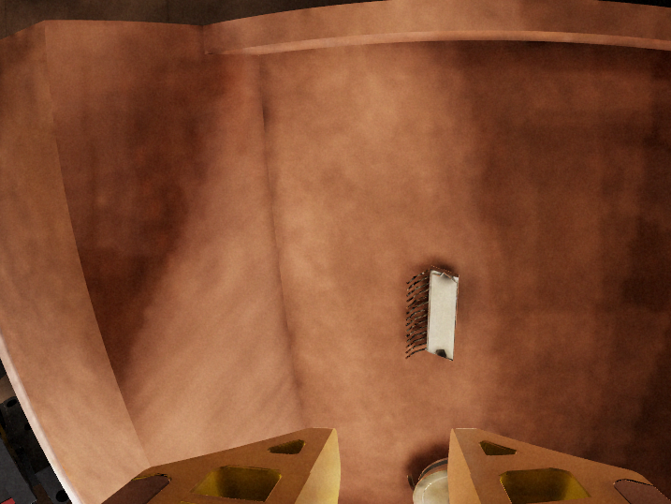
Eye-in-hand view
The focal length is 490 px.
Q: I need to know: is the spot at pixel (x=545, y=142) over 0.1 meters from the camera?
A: Yes.
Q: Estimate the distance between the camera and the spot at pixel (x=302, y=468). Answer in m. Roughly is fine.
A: The spot at pixel (x=302, y=468) lies at roughly 0.07 meters from the camera.
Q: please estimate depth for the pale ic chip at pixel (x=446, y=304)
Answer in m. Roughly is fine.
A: The distance from the camera to the pale ic chip at pixel (x=446, y=304) is 0.15 meters.
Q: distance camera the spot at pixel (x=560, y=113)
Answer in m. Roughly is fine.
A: The spot at pixel (x=560, y=113) is at a depth of 0.13 meters.
